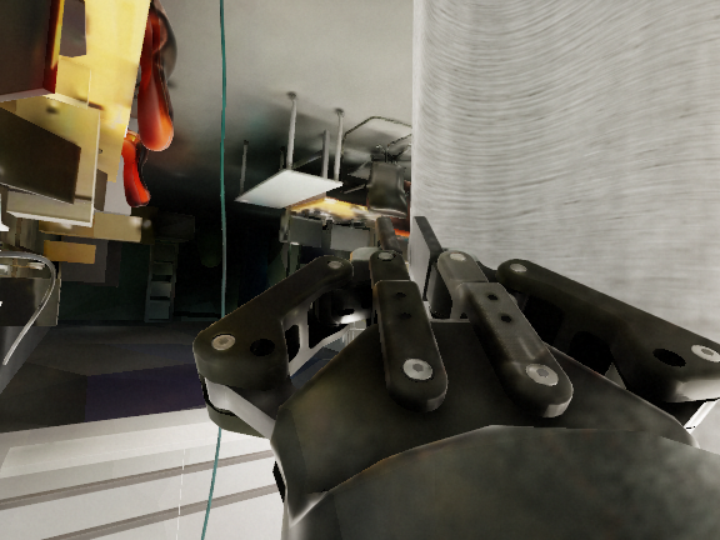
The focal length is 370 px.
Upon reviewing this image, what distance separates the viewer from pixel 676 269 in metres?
0.16

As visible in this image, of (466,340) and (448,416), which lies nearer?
(448,416)

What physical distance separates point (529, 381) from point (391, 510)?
47mm

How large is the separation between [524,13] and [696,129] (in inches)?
4.55

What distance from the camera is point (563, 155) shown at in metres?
0.20

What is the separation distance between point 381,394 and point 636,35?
19.6cm

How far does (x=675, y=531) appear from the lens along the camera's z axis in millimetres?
36

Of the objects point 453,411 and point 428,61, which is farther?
point 428,61

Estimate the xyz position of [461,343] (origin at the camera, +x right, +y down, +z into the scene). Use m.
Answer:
(0.025, 0.018, 0.096)

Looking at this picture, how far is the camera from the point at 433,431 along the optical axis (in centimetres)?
7.3

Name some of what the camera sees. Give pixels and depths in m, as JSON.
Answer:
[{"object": "chair", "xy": [160, 41], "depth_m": 1.610}]

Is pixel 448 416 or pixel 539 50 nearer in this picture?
pixel 448 416

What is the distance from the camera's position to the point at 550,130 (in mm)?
209

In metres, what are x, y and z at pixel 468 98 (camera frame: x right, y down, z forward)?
(0.061, -0.100, 0.224)

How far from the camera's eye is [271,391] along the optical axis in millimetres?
86

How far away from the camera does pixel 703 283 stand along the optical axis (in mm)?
156

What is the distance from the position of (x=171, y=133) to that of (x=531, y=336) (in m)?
2.01

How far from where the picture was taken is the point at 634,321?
0.10 m
